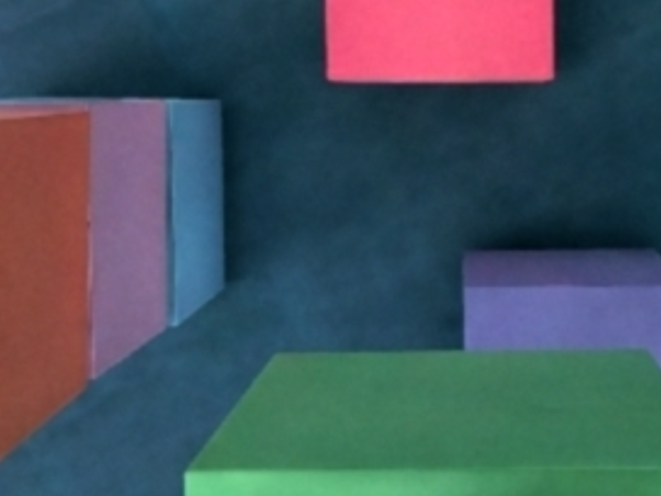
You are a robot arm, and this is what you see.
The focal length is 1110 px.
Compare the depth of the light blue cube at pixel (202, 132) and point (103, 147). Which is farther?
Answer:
the light blue cube at pixel (202, 132)
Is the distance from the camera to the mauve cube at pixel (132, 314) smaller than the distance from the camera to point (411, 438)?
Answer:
no
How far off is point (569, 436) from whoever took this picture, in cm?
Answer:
15.9 cm
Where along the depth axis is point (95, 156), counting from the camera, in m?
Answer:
0.291 m
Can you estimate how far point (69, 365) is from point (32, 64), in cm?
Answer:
17.9 cm
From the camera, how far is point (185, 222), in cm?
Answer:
37.0 cm
